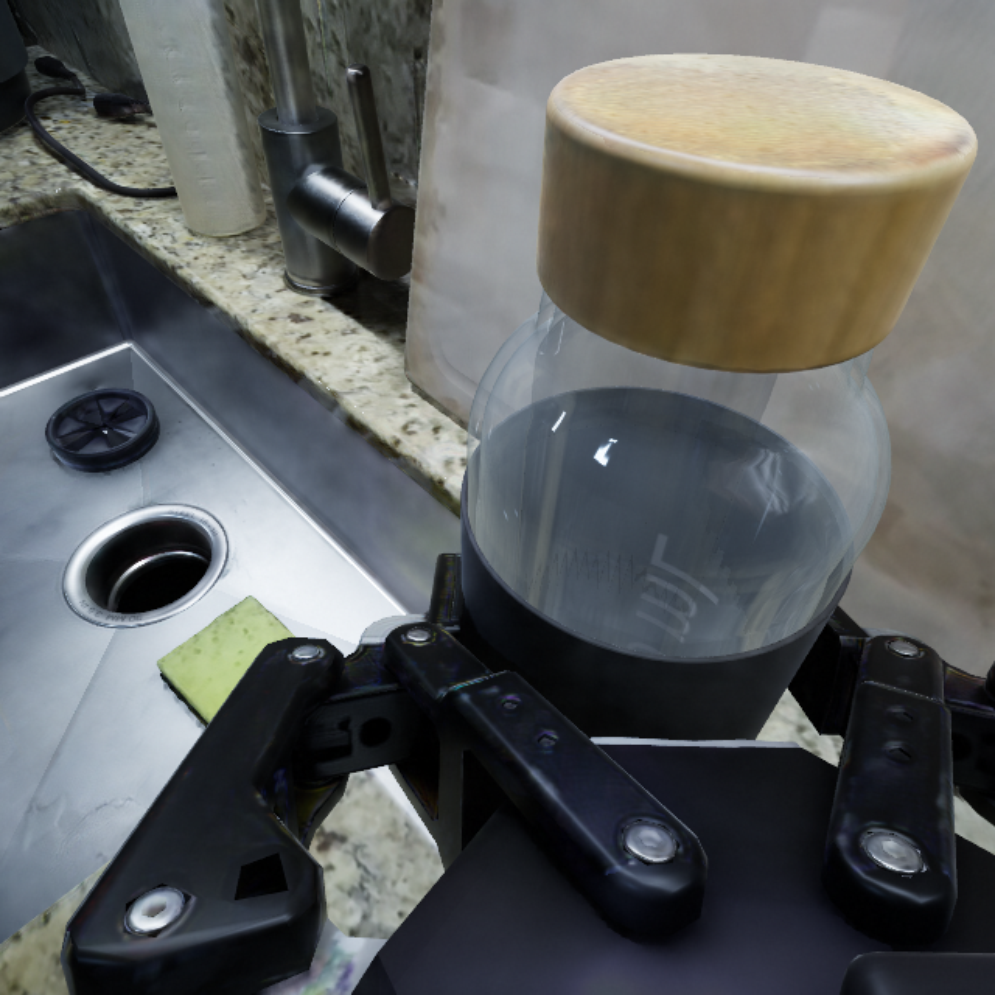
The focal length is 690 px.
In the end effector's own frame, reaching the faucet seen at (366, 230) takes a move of 0.102 m to the left, 0.092 m up and 0.264 m forward.
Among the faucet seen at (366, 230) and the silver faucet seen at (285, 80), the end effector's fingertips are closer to the faucet.
